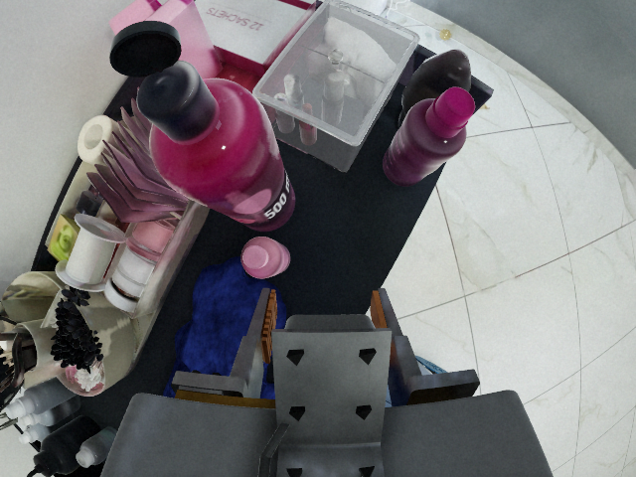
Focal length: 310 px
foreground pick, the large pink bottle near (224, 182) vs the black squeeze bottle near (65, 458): The large pink bottle.
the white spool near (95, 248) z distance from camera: 24.2 centimeters.
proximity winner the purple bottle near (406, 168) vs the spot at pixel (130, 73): The spot at pixel (130, 73).
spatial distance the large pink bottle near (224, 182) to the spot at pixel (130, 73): 6.6 centimeters.
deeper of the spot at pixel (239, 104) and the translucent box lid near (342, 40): The translucent box lid near (342, 40).
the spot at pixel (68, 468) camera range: 22.2 centimeters.
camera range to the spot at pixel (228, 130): 13.0 centimeters.
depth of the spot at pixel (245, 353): 11.5 centimeters.
